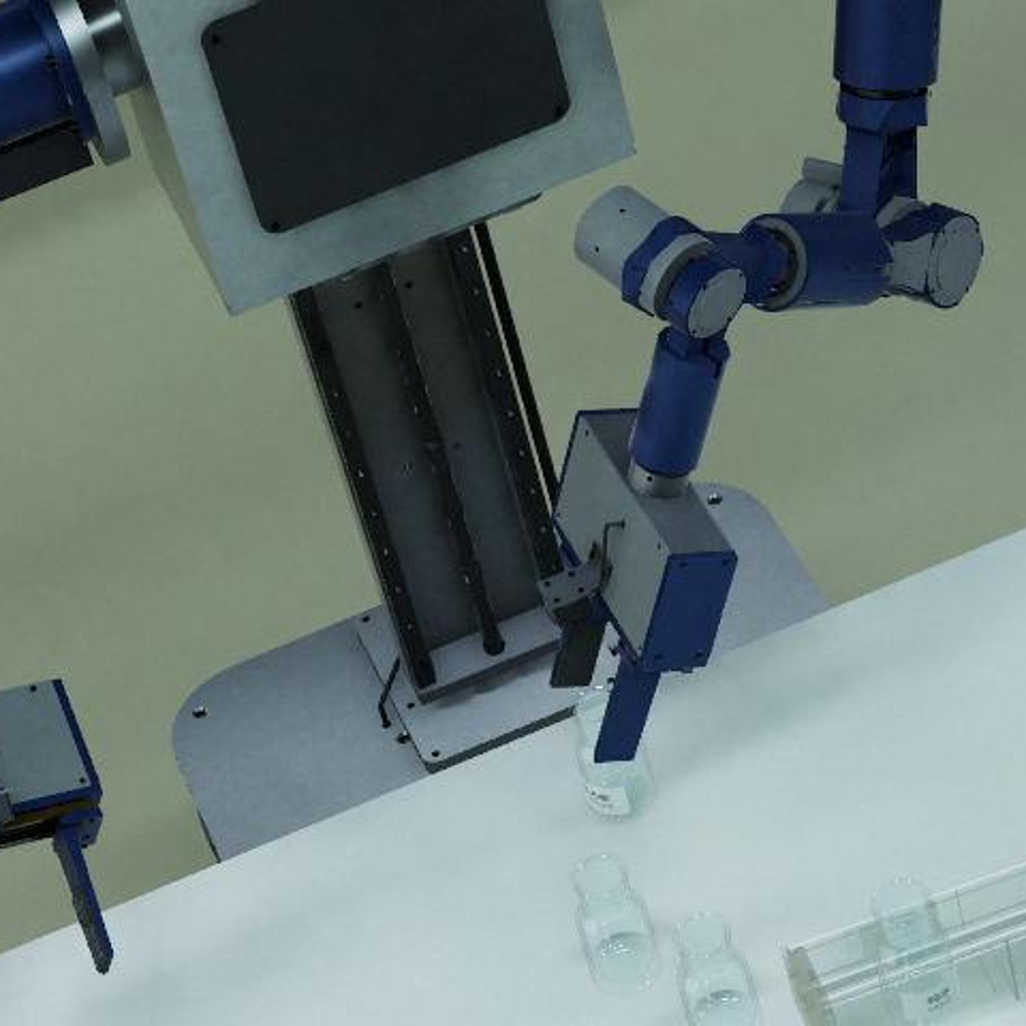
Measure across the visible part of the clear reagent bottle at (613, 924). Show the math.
True size ≈ 4.4 cm
Edge pixels: (579, 934), (649, 915)
Size in the image = √((649 - 579)² + (934 - 915)²) = 73 px
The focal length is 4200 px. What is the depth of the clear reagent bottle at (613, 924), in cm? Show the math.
Depth = focal length · true size / size in the image = 4200 · 4.4 / 73 = 253.2 cm
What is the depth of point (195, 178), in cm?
257.4
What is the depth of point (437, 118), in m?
2.601
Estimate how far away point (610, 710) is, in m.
2.558
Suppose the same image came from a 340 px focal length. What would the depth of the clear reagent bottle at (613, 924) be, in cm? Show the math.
Depth = focal length · true size / size in the image = 340 · 4.4 / 73 = 20.5 cm
